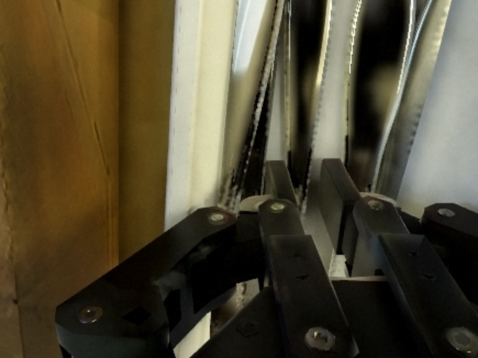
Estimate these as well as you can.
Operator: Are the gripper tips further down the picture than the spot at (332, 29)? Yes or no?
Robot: Yes
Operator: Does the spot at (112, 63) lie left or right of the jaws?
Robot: Left
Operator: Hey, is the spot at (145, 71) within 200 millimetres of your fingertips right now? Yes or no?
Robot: Yes
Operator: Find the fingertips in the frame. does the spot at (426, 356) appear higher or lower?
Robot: Lower
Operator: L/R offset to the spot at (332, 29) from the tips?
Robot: 7 millimetres right
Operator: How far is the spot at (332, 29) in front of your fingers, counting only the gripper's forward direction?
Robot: 8 millimetres
